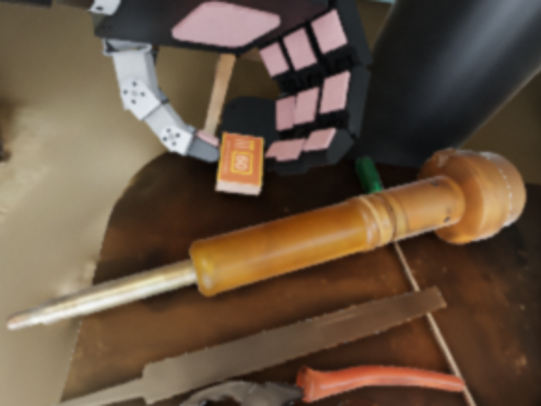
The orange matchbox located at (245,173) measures 0.041 m across.
